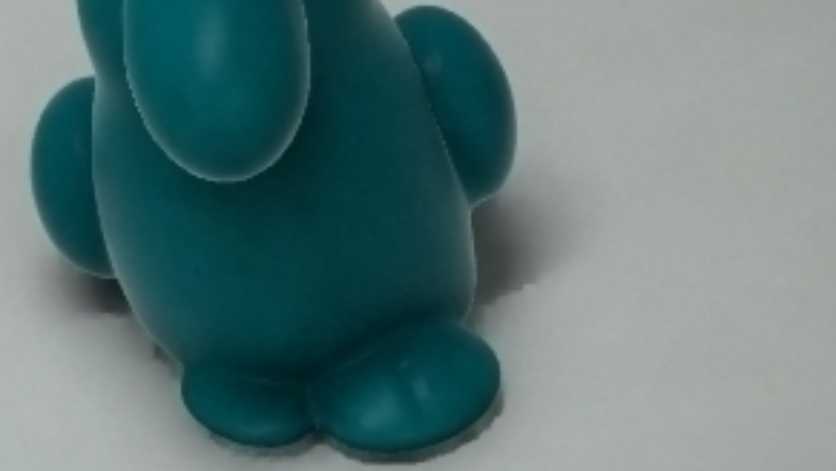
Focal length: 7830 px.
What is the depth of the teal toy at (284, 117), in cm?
88.4
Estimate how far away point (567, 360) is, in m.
0.869
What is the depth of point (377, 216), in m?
0.849
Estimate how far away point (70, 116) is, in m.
0.870
